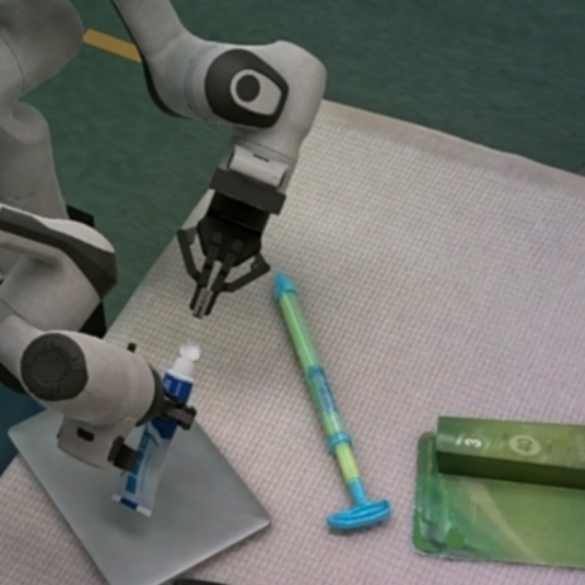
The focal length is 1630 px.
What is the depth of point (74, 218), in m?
2.336
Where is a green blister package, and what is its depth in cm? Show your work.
Pixel: (462, 505)
Endpoints: (543, 566), (556, 423)
Apparent size = √((556 − 543)² + (566 − 423)²) = 144 px
True size ≈ 18.2 cm
Distance = focal length × true size / apparent size = 1630 × 18.2 / 144 = 206.0 cm
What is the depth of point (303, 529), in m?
1.993
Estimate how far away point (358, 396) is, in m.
2.127
